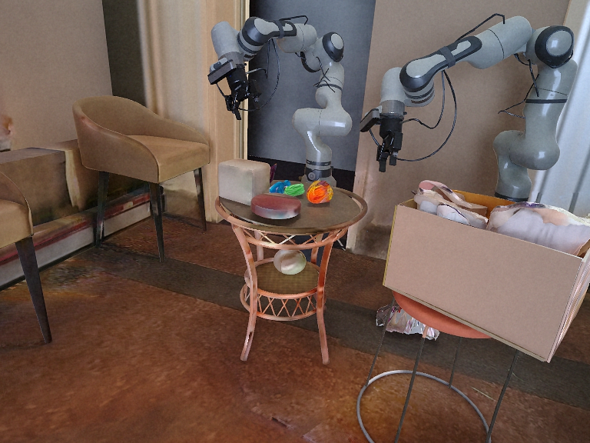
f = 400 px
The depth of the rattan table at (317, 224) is 108.7 cm.
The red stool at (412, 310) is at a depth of 92.3 cm.
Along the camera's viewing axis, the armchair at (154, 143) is 199.1 cm out.
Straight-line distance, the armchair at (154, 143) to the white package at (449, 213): 159.7 cm.
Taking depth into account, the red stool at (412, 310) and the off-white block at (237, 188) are 59.4 cm apart.
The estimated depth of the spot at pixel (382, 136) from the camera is 135.5 cm.
